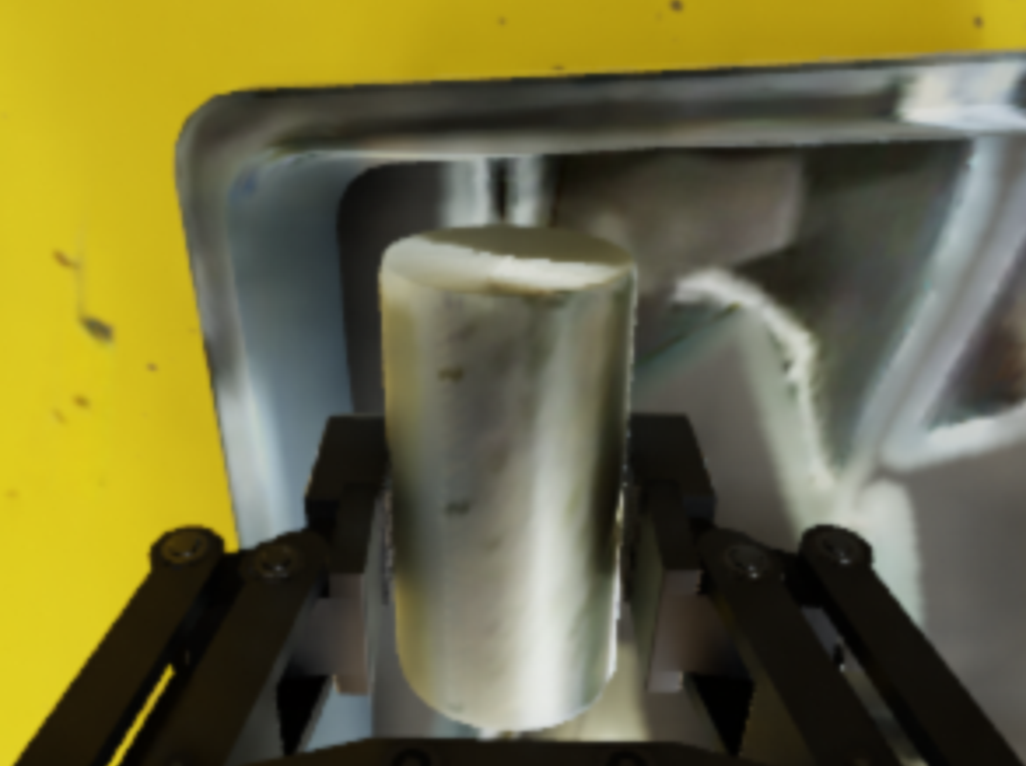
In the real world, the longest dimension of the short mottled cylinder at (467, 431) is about 2.4 inches.
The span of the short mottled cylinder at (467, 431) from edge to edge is 1.1 inches.
